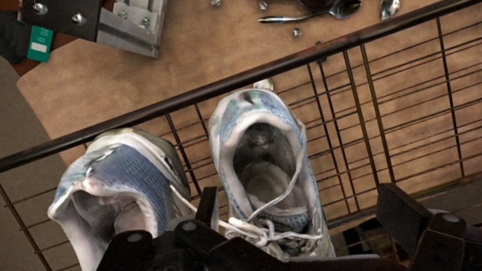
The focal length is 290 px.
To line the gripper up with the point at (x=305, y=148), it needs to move 0.020 m to the right.
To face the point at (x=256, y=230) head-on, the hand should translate 0.021 m to the left and 0.036 m down.
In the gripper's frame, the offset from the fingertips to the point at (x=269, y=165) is 0.004 m to the left, 0.019 m down and 0.100 m forward.
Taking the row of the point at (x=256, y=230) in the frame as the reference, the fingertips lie above it.
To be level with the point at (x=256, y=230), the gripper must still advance 0.017 m.
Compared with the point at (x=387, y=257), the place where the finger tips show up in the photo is higher.
